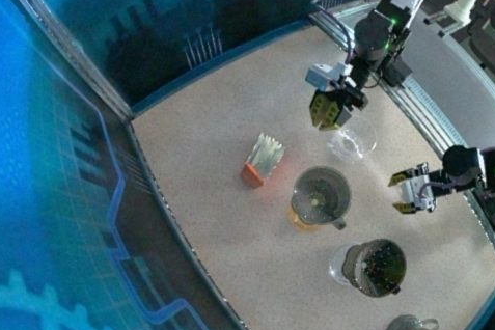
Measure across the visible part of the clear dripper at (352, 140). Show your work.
Real size ≈ 12.1 cm
Endpoints: (336, 156), (371, 123)
Size in the image = √((371 - 336)² + (156 - 123)²) = 48 px
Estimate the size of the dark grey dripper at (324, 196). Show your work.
Real size ≈ 10.6 cm
Endpoints: (292, 191), (351, 201)
Size in the image = √((351 - 292)² + (201 - 191)²) = 60 px
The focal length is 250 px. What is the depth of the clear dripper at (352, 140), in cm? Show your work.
Distance = focal length · real size / size in the image = 250 · 12.1 / 48 = 63.0 cm
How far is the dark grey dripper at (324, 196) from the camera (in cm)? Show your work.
Distance = focal length · real size / size in the image = 250 · 10.6 / 60 = 44.2 cm
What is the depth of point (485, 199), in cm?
56.9
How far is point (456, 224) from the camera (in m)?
0.563
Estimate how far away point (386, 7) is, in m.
0.360
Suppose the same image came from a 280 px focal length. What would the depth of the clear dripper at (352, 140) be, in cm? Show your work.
Distance = focal length · real size / size in the image = 280 · 12.1 / 48 = 70.6 cm
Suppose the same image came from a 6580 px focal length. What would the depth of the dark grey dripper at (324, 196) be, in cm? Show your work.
Distance = focal length · real size / size in the image = 6580 · 10.6 / 60 = 1162.5 cm
